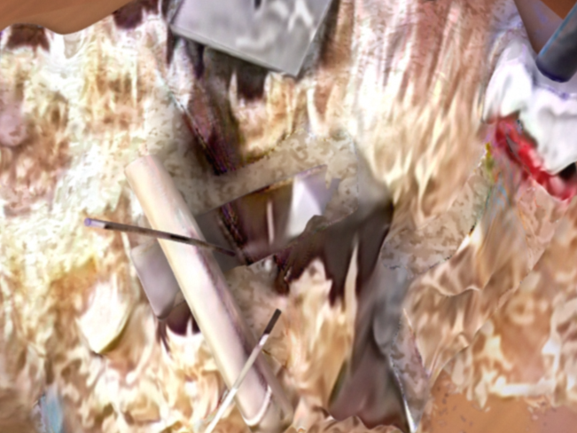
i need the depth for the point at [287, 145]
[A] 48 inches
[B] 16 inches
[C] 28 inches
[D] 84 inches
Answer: B
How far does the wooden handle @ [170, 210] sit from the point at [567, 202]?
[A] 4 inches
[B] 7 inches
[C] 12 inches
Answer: C
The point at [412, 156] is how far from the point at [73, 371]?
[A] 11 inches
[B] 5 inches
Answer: A
